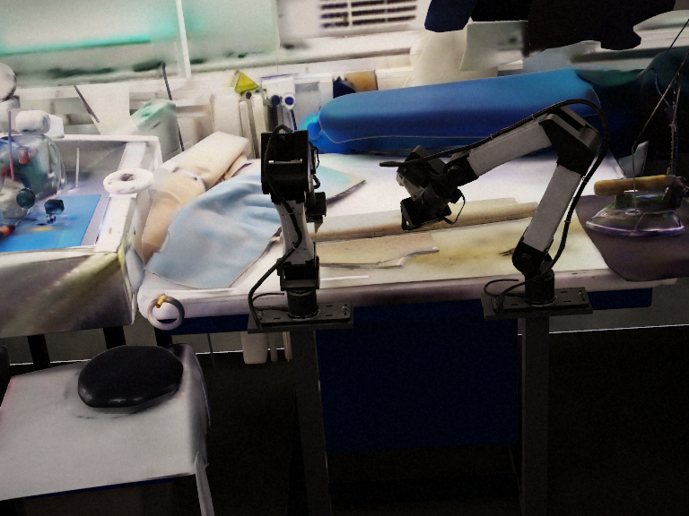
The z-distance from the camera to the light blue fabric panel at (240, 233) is 2.78 meters.
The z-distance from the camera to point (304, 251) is 2.33 meters.
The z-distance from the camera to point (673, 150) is 2.71 meters.
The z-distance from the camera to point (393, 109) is 3.11 meters.
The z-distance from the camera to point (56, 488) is 2.20 meters.
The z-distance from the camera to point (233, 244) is 2.75 meters.
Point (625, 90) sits 3.12 meters from the camera.
